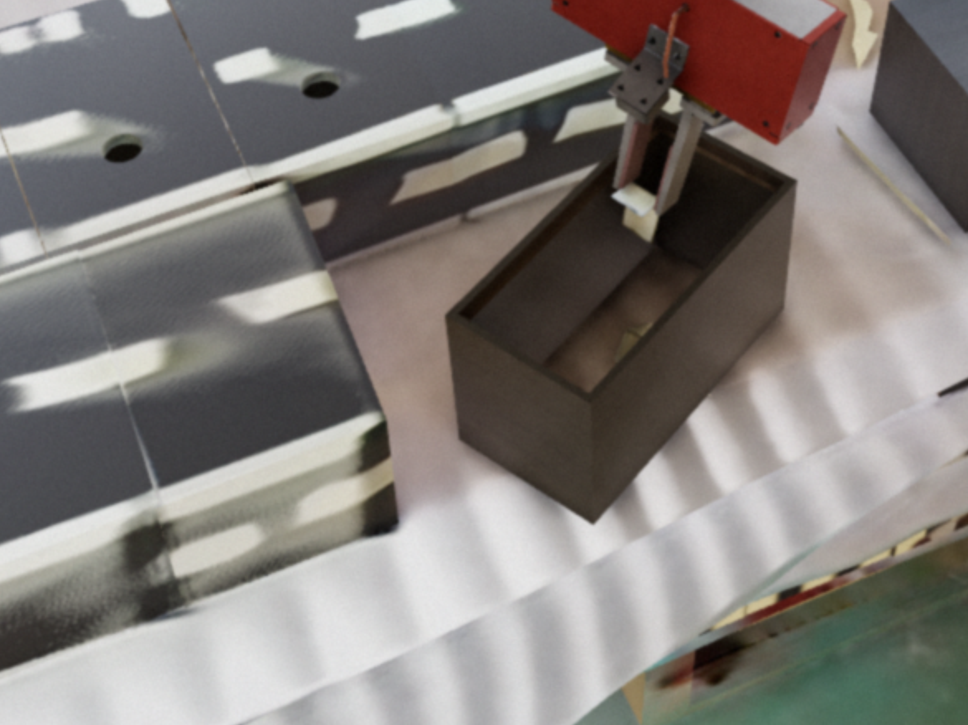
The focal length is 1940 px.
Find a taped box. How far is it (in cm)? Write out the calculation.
Pixel: (331, 55)
Endpoints: (231, 138), (413, 53)
Apparent span = sqrt((413 - 231)**2 + (138 - 53)**2) = 201 px
Actual span ~ 13.9 cm
Depth = focal length * actual span / apparent span = 1940 * 13.9 / 201 = 134.2 cm
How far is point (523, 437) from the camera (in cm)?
119.4
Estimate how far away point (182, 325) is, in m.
1.176
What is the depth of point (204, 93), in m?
1.307
